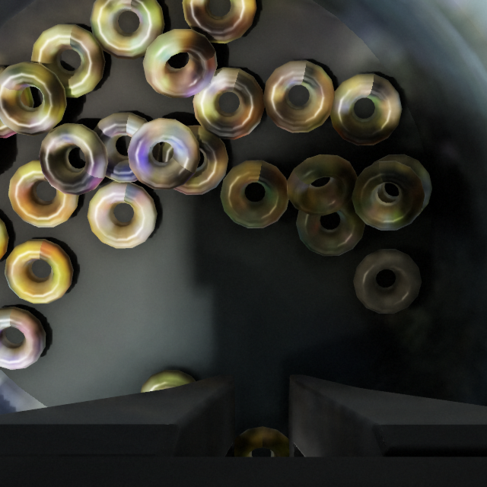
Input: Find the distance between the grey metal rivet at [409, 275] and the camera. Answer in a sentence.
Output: The distance between the lens and the grey metal rivet at [409, 275] is 13.7 cm.
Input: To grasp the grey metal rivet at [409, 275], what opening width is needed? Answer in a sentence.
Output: To fit around the grey metal rivet at [409, 275], the fingers should spread 1.1 cm.
